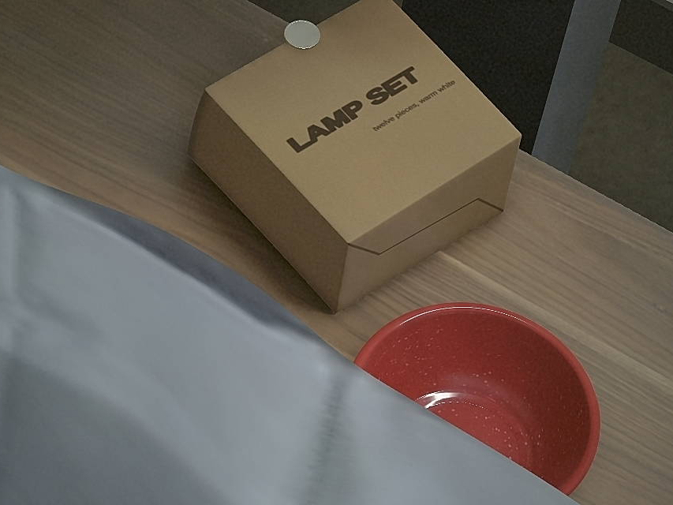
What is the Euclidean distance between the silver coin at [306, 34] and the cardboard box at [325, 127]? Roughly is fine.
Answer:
8 cm
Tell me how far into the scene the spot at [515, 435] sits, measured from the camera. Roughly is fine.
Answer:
183 cm
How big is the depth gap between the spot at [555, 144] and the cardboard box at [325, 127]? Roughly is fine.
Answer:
59 cm
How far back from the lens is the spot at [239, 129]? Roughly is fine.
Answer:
184 cm
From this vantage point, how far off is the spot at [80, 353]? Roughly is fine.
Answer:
92 cm
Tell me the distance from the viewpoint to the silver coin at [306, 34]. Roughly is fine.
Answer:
189 cm
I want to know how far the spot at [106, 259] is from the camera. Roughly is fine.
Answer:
86 cm
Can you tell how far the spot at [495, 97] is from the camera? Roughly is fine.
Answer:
233 cm
